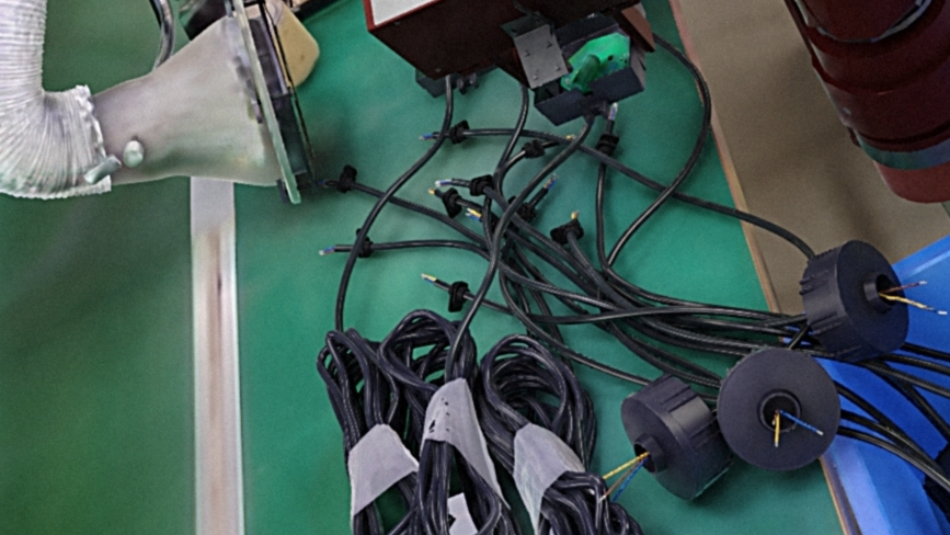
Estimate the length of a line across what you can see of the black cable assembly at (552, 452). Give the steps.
Actual size ~ 6.3 cm
Edges: (508, 471), (597, 435)
Apparent size = sqrt((597 - 508)**2 + (471 - 435)**2) = 96 px
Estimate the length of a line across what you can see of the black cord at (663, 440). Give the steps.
Actual size ~ 7.1 cm
Edges: (661, 375), (665, 488)
Apparent size = sqrt((665 - 661)**2 + (488 - 375)**2) = 113 px
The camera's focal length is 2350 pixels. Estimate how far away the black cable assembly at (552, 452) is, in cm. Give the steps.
Depth = focal length * actual size / apparent size = 2350 * 6.3 / 96 = 154.2 cm
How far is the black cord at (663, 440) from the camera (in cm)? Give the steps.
Depth = focal length * actual size / apparent size = 2350 * 7.1 / 113 = 147.7 cm
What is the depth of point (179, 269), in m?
1.89
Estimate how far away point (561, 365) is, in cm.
151.7
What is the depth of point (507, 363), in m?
1.53
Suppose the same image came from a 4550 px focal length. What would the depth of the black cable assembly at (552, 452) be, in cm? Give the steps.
Depth = focal length * actual size / apparent size = 4550 * 6.3 / 96 = 298.6 cm
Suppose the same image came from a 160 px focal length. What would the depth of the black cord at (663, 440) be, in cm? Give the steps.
Depth = focal length * actual size / apparent size = 160 * 7.1 / 113 = 10.1 cm
